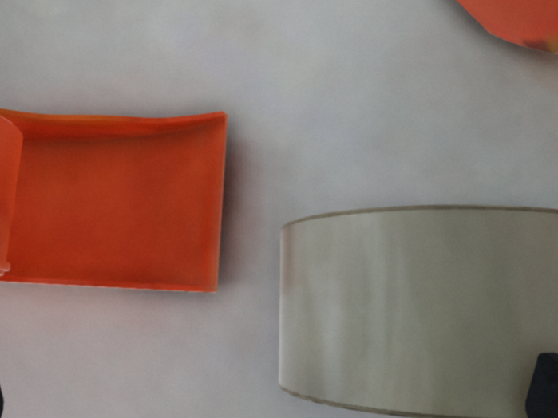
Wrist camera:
1. Please verify whether the lens is less than 30 centimeters from point (120, 171).
Yes
2. Compute the depth of the beige tape roll at (401, 295) in camera coordinates. Answer in cm. Roughly is fine. Reply in plain English.
Depth: 13 centimeters.
3. Depth check: which is nearer the camera, point (497, 404) or point (309, 29)? Reply in plain English.
Point (497, 404) is nearer the lens.
4. What distance is point (82, 406) from the camera at? Answer in cm. Roughly is fine. Reply in plain English.
Estimated at 24 centimeters.
5. Tell me how far into the scene point (183, 281) sits, measured from the camera. Answer in cm. Roughly is fine. Reply in plain English.
The depth is 22 centimeters.
6. Is it point (546, 223) or point (341, 191) that's farther from the camera? Reply in plain English.
point (341, 191)
7. Work out how far the beige tape roll at (401, 295) is from point (120, 171). Answer in cm. Roughly is fine. Reply in plain English.
roughly 16 centimeters
